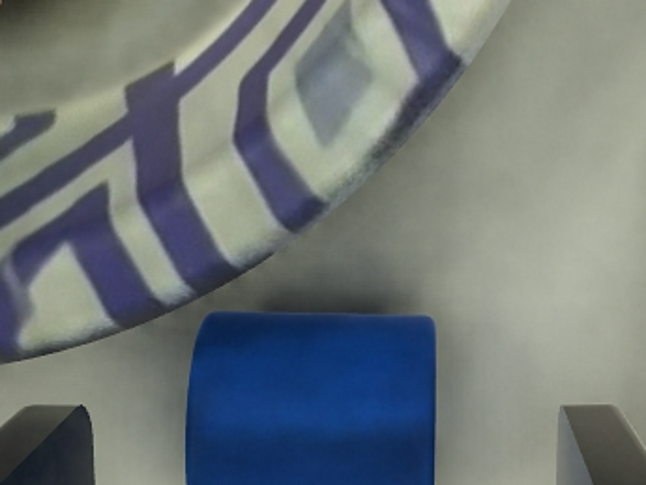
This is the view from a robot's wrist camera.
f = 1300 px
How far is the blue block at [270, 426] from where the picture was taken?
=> ~14.4 centimeters.
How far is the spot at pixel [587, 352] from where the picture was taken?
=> ~16.9 centimeters.
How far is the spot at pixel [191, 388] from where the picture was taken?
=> ~14.6 centimeters.
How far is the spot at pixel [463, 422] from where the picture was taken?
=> ~17.2 centimeters.
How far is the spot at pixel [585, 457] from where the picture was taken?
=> ~11.3 centimeters.
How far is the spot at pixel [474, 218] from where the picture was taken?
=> ~16.8 centimeters.
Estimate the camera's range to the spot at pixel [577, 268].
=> ~16.8 centimeters.
